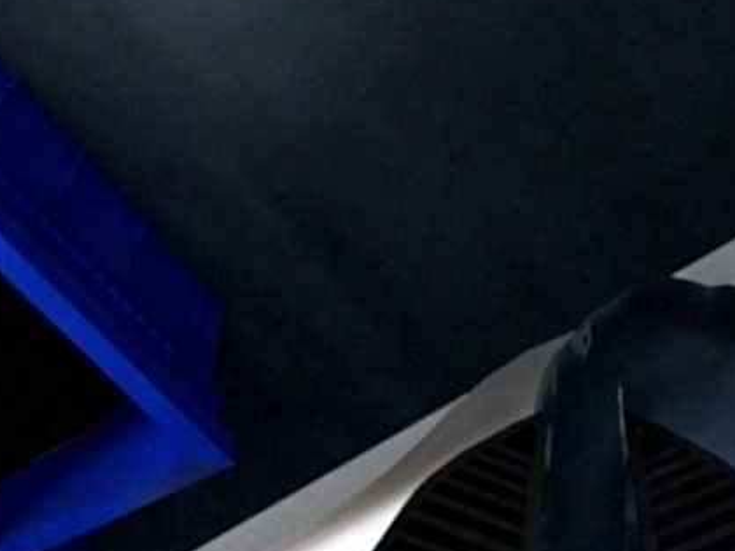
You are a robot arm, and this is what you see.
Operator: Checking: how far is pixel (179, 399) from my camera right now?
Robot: 0.911 meters.
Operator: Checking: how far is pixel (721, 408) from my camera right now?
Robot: 0.136 meters.
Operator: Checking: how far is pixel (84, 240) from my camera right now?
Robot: 0.943 meters.
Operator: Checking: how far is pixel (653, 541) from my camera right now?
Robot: 0.118 meters.
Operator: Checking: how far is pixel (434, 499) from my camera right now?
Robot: 0.127 meters.
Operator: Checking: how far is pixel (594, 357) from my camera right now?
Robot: 0.134 meters.
